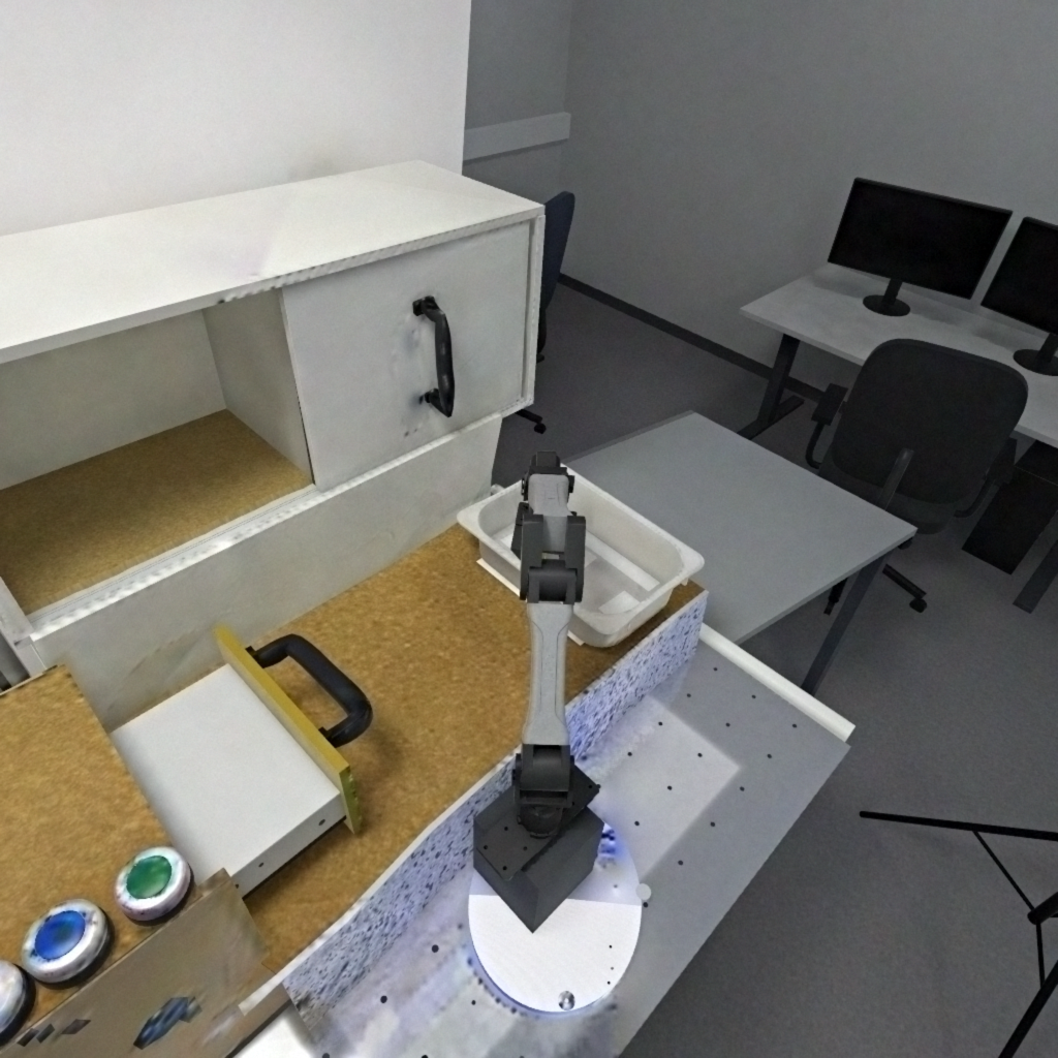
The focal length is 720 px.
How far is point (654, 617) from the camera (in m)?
1.392
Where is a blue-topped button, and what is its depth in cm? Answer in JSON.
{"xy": [101, 944], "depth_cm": 70.3}
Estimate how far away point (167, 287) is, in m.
0.933
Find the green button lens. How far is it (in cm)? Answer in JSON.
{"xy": [150, 873], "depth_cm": 73.8}
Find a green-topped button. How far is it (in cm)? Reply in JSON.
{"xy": [156, 905], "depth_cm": 72.0}
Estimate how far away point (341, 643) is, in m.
1.306
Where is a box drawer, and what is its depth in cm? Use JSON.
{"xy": [235, 771], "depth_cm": 98.8}
